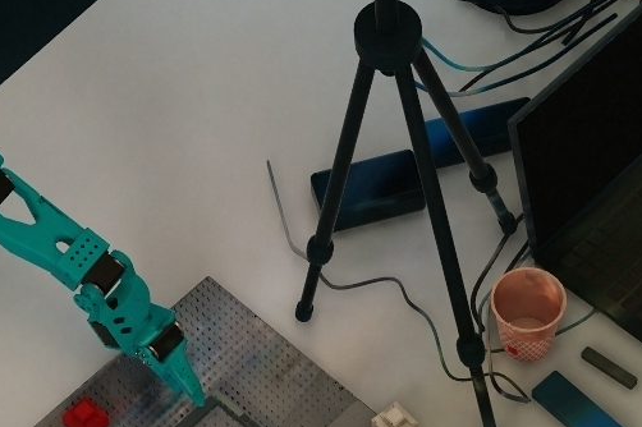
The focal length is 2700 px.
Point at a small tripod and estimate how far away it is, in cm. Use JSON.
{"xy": [394, 27], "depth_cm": 231.0}
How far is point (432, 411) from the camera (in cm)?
263.2
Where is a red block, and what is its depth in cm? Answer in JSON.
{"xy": [79, 414], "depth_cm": 261.4}
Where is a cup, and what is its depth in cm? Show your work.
Location: (526, 339)
Edges: (507, 355), (540, 269)
Span in pixels = sqrt((540 - 507)^2 + (355 - 269)^2) = 92 px
Actual span: about 9.4 cm
Depth = focal length * actual span / span in pixels = 2700 * 9.4 / 92 = 275.9 cm
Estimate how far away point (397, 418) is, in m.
2.59
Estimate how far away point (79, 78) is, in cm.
289.6
